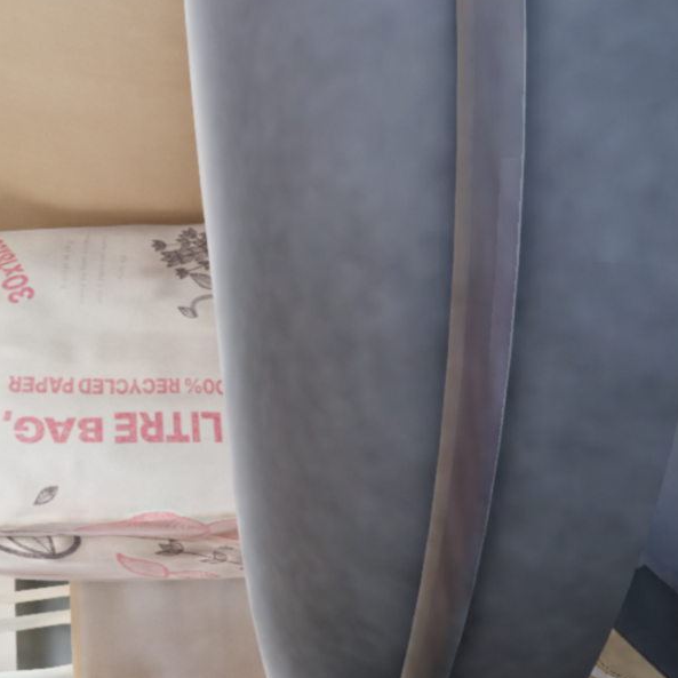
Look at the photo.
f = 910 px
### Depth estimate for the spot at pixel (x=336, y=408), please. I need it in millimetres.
80

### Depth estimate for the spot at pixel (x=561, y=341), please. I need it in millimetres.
73

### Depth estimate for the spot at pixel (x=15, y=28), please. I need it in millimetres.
680

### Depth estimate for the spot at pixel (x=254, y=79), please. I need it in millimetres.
80

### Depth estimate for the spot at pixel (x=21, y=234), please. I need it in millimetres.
831

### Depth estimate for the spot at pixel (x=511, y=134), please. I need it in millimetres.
67

